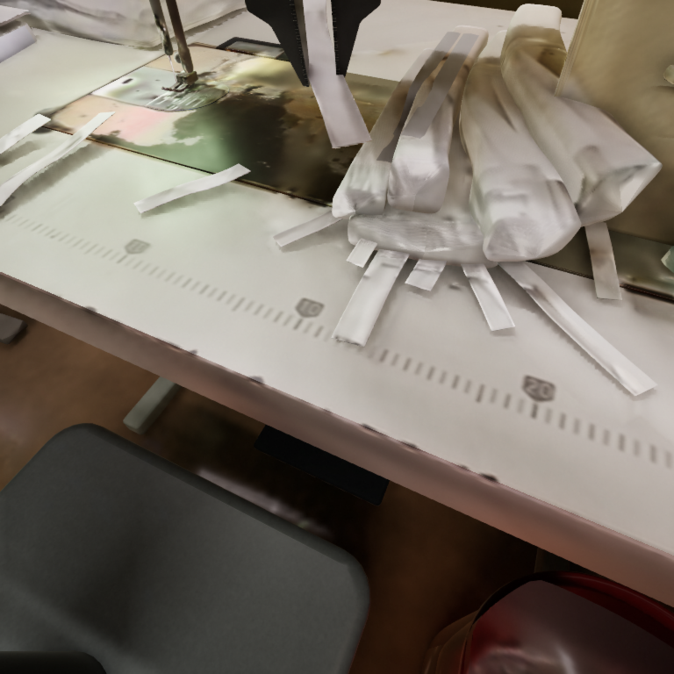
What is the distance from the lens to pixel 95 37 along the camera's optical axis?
396mm

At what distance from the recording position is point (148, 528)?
57.4 cm

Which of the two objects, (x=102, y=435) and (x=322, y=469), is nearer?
(x=102, y=435)

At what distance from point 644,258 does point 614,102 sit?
76 mm

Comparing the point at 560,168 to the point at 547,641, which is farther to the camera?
the point at 547,641

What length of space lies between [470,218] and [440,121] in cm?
5.1

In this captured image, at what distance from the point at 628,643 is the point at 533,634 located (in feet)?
0.281

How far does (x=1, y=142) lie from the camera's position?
0.860 feet

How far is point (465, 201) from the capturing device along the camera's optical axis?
7.82 inches

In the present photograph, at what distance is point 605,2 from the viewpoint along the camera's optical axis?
0.157 metres

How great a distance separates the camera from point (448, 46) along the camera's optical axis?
25.6 centimetres

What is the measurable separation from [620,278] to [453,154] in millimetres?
106

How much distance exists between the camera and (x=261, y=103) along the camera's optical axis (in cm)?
31.1

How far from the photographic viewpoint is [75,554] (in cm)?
55.5

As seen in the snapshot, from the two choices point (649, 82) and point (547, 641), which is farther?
point (547, 641)

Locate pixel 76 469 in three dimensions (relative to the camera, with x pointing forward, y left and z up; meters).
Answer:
(0.626, 0.402, -0.205)

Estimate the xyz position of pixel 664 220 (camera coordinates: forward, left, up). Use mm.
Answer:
(201, -162, 57)
